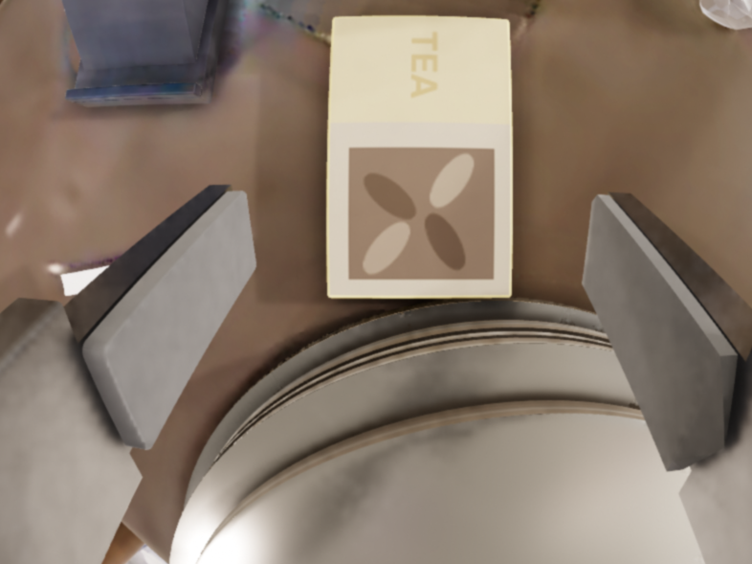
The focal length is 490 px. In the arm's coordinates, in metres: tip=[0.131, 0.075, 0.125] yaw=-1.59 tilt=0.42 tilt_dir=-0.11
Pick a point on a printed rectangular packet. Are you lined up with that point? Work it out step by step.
Printed rectangular packet: at (393, 79)
Where the gripper would land: (413, 228)
Offset right in the picture ≈ -0.007 m
Offset up in the picture ≈ 0.047 m
Picture right, in the arm's axes = (cos(yaw), sin(yaw)) = (cos(-1.59), sin(-1.59)) = (-0.019, -1.000)
Picture up, in the arm's axes = (-sin(yaw), cos(yaw)) = (1.000, -0.019)
Move = offset right × picture right + offset up × picture up = -0.007 × (-0.019, -1.000) + 0.047 × (1.000, -0.019) = (0.047, 0.006) m
Goal = tip + move = (0.131, 0.075) + (0.047, 0.006) = (0.178, 0.081) m
Length of the move = √(0.047² + 0.006²) = 0.047 m
Lined up (within 0.02 m)? 0.047 ≥ 0.02, so no
